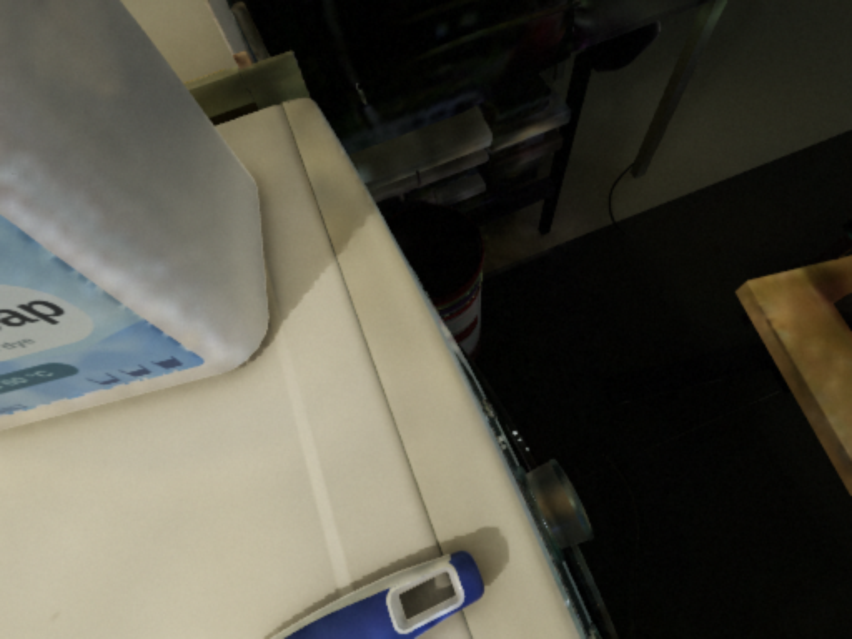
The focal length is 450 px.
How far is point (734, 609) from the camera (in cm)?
100.6
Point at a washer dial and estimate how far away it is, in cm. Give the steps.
Location: (561, 491)
Endpoints: (542, 514), (578, 496)
Size in pixels = √((578 − 542)² + (514 − 496)²) = 40 px
Actual size ≈ 2.4 cm
Distance from the camera = focal length × actual size / size in pixels = 450 × 2.4 / 40 = 27.0 cm
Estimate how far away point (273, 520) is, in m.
0.224
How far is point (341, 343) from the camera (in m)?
0.258
